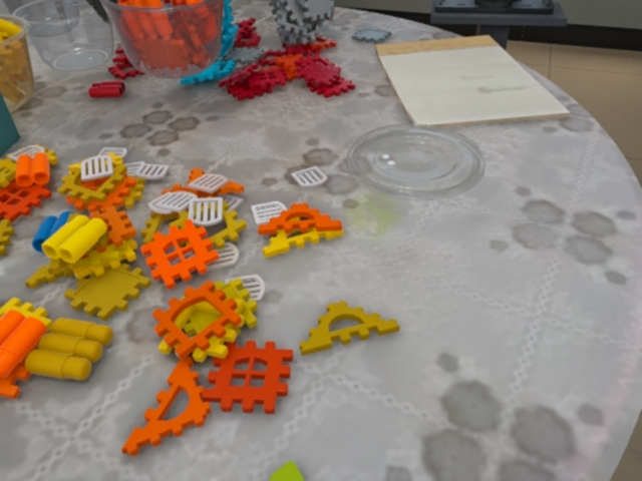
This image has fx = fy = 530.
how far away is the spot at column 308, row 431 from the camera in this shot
About 32.7 cm.
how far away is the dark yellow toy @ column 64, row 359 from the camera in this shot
About 35.7 cm.
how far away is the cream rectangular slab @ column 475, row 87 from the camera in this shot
About 69.2 cm.
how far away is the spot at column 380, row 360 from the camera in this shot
About 36.7 cm.
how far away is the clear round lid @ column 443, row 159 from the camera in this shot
About 56.4 cm.
